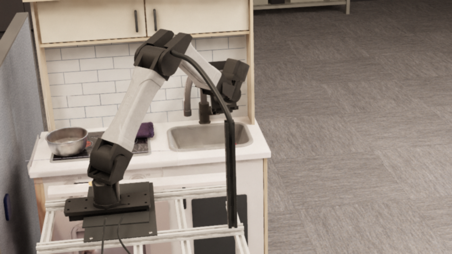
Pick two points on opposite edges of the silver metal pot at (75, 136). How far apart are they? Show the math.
Actual size ≈ 10.7 cm
Edges: (47, 143), (86, 139)
Apparent size = √((86 − 47)² + (143 − 139)²) = 39 px
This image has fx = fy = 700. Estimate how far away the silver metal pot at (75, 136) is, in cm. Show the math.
Distance = focal length × actual size ÷ apparent size = 700 × 10.7 ÷ 39 = 192.1 cm
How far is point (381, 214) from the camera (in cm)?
287.1
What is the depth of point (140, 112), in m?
1.641
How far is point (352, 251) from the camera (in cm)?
262.5
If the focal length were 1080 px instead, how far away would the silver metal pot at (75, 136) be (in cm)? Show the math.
Distance = focal length × actual size ÷ apparent size = 1080 × 10.7 ÷ 39 = 296.3 cm
